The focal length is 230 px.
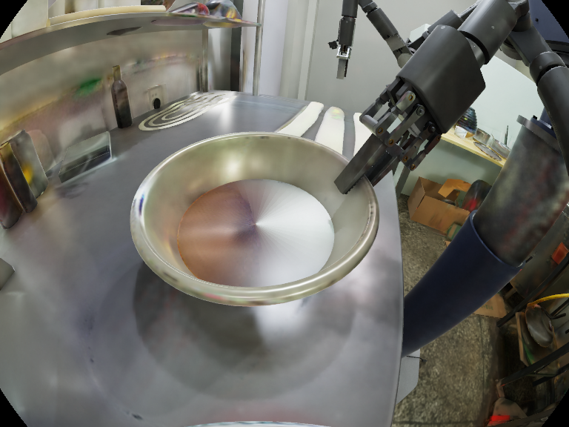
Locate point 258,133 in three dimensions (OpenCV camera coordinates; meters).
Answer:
(-0.033, -0.104, 0.287)

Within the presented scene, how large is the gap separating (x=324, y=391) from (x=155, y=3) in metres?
0.78

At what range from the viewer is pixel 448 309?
407 mm

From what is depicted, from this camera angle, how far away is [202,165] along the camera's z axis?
0.899ft

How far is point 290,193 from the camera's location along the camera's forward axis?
290mm

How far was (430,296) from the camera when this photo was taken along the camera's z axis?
455 millimetres

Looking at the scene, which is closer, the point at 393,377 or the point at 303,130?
the point at 393,377

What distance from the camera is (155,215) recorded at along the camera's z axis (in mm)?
205

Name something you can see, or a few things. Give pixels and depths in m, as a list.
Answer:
- kitchen scale (98,145): 0.417 m
- wall socket (156,93): 0.682 m
- dark sauce bottle (121,115): 0.528 m
- steel basin (291,207): 0.270 m

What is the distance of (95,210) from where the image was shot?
0.29 m

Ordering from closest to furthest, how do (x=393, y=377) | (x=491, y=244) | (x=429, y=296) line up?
(x=393, y=377) < (x=491, y=244) < (x=429, y=296)

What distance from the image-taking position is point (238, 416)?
0.14 meters

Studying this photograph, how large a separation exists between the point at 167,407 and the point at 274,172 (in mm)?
297

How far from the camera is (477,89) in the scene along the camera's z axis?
0.15m

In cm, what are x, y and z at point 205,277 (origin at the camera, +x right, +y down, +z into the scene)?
(-7.1, 5.8, 19.3)

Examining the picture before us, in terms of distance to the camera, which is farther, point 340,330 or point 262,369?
point 340,330

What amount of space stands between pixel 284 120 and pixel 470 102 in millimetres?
530

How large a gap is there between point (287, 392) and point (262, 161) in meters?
0.27
